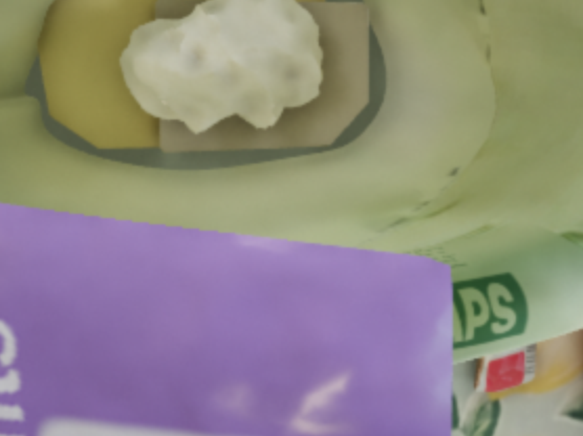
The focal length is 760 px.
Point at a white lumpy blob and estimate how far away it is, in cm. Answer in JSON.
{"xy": [250, 38], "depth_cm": 30.1}
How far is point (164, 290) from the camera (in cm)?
6.9
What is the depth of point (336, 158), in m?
0.36
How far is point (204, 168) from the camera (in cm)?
38.7
